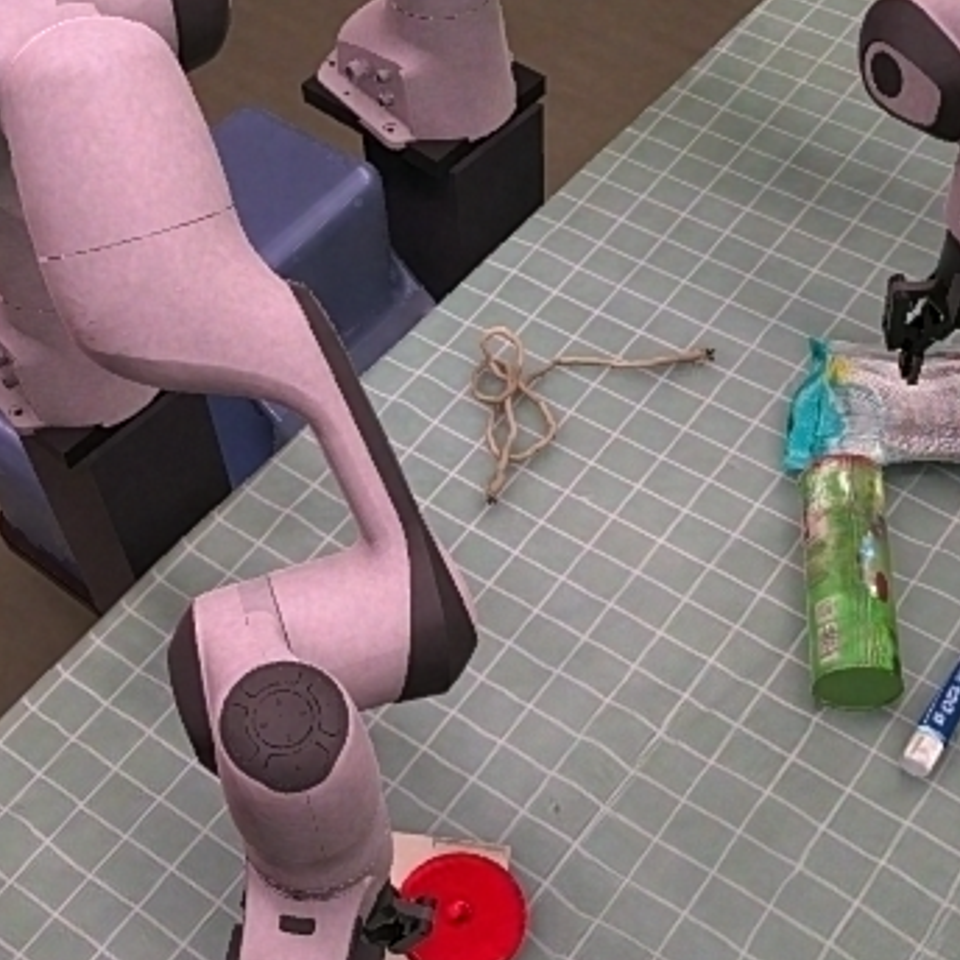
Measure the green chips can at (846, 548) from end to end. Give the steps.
Real span ≈ 20.6 cm
Edge pixels: (839, 460), (860, 711)
Span in pixels = √((860 − 839)² + (711 − 460)²) = 252 px
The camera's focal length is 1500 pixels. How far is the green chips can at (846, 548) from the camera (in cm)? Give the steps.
Distance from the camera = focal length × real span ÷ span in pixels = 1500 × 20.6 ÷ 252 = 122.6 cm
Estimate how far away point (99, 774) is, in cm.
120.5
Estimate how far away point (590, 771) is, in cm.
116.5
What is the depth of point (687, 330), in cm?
141.1
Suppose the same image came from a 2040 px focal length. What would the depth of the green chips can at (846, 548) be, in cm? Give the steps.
Distance from the camera = focal length × real span ÷ span in pixels = 2040 × 20.6 ÷ 252 = 166.8 cm
